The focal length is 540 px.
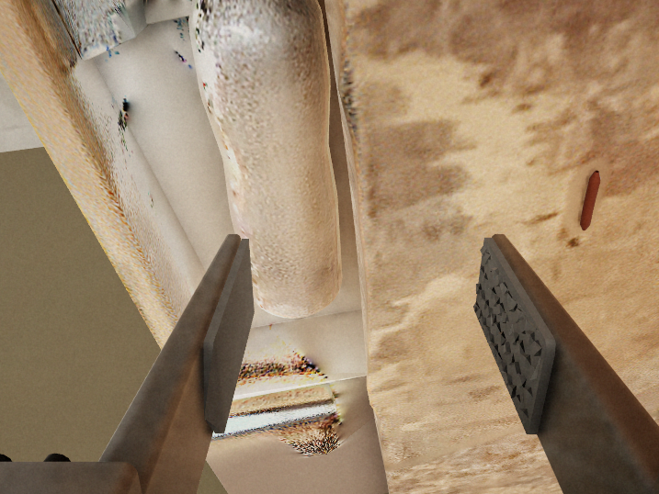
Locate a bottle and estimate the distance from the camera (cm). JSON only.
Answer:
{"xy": [267, 95], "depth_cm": 21.5}

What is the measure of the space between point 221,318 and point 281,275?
0.572 ft

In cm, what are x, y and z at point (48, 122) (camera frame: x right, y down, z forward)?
(-11.0, -4.9, 21.4)

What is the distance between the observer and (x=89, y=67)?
246 millimetres

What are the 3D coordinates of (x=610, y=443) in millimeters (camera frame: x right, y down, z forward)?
(44, 31, 85)

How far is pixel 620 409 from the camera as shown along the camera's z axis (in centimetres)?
8.8

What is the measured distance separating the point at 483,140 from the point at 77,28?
17.2 cm

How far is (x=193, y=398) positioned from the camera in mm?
102

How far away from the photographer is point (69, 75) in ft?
0.720

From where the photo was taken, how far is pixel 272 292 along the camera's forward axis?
303 mm

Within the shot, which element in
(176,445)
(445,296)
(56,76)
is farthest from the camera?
(445,296)

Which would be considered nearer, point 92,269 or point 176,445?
point 176,445

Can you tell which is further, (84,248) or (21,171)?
(21,171)

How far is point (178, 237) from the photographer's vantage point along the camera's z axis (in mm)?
325

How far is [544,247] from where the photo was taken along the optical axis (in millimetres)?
248

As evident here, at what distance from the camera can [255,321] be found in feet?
1.340

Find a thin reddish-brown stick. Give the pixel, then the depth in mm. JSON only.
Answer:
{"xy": [587, 208], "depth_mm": 227}

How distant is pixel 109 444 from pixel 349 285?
0.313 m

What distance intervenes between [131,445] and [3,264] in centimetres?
99.7
